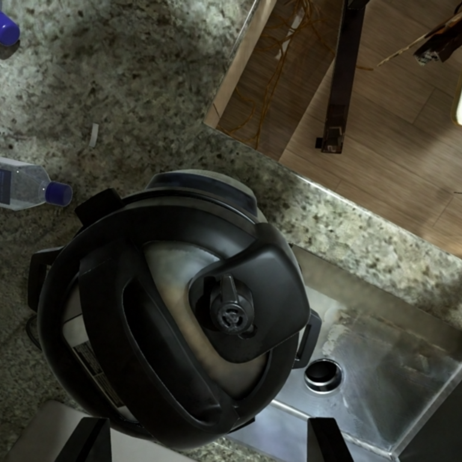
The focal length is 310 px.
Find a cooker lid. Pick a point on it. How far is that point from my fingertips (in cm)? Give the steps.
Where the fingertips would meet: at (211, 432), depth ≈ 9.6 cm
Cooker lid: at (155, 341), depth ≈ 23.4 cm
Forward = object depth - fingertip depth = 23.4 - 9.6 = 13.8 cm
Right of the fingertips ≈ -5.0 cm
Down from the fingertips ≈ 2.1 cm
Total distance = √(forward² + right² + down²) = √(13.8² + (-5.0)² + 2.1²) = 14.8 cm
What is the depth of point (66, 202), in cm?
43.6
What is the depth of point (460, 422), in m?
0.65
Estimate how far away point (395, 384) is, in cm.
71.2
